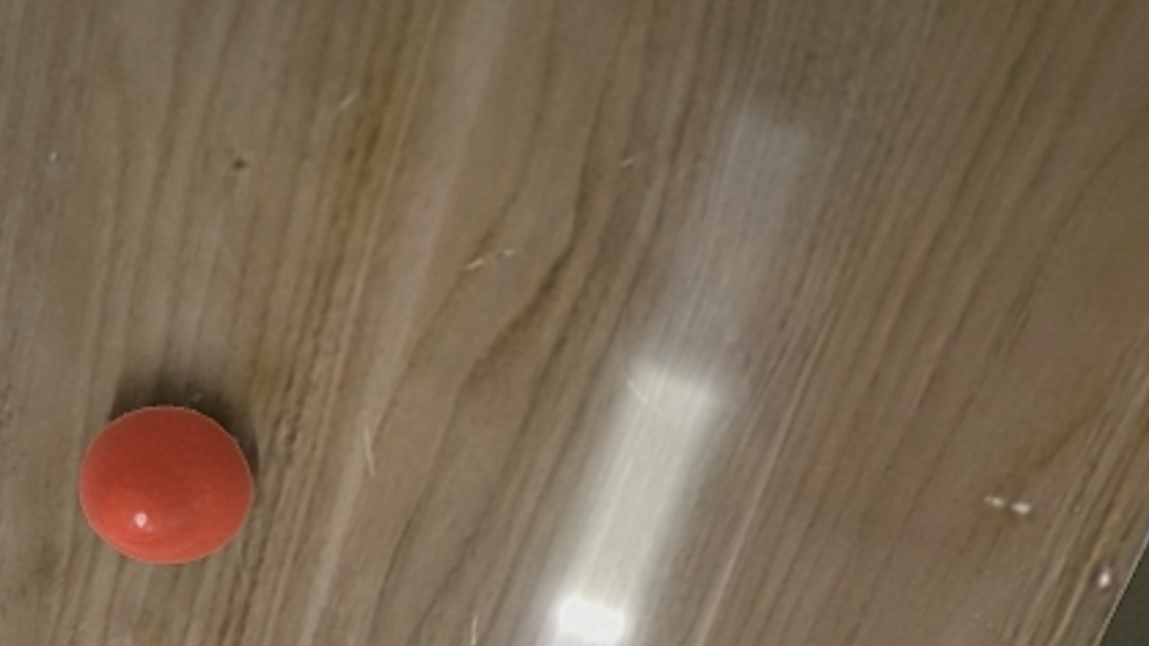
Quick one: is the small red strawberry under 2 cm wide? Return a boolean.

False

